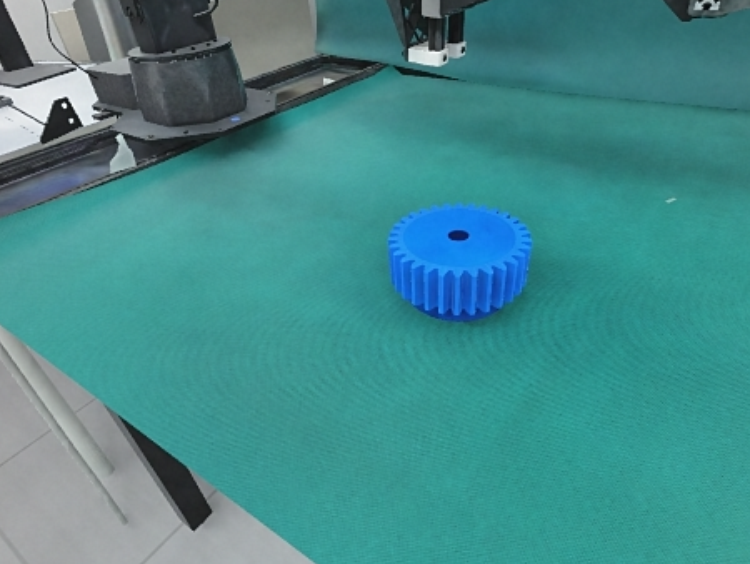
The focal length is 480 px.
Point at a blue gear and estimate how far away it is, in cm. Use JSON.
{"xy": [427, 264], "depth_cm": 30.5}
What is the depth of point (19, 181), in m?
0.59
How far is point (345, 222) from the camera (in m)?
0.45
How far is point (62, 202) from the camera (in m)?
0.49
